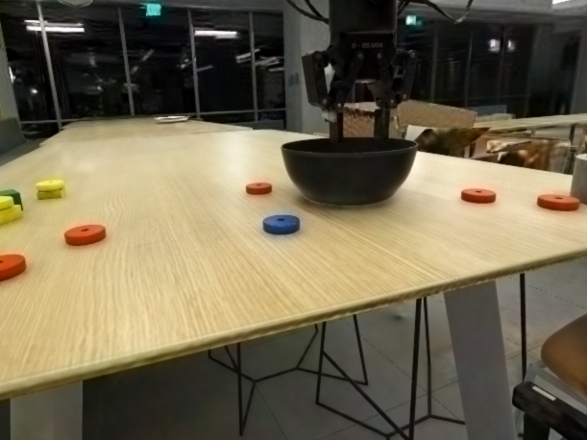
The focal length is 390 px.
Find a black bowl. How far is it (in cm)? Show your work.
Location: (321, 175)
Opposite edges: (287, 171), (409, 171)
Span in the image = 409 - 287 = 122 px
Physical span: about 14.4 cm
Depth = focal length * physical span / span in the image = 390 * 14.4 / 122 = 46.0 cm
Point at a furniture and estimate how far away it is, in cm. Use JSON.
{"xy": [418, 306], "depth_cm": 98.2}
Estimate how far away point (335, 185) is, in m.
0.435
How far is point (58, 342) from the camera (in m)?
0.217
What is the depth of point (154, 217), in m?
0.449
